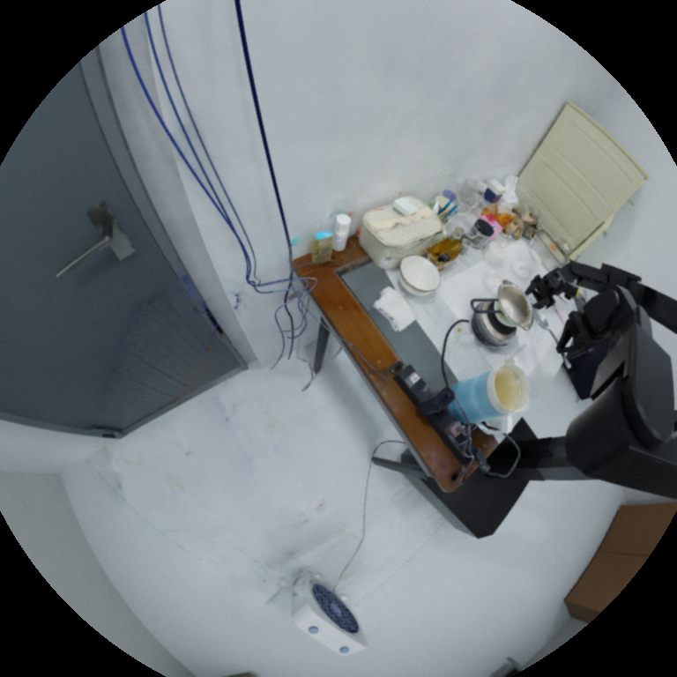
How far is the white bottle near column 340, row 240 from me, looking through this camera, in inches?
25.2

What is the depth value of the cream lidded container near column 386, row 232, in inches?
23.2

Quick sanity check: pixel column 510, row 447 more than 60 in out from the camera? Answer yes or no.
No.

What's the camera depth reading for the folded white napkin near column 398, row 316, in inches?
24.6

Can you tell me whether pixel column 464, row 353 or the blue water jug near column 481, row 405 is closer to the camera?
blue water jug near column 481, row 405

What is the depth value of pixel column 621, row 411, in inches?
5.0

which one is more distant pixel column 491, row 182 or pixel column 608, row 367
pixel column 491, row 182

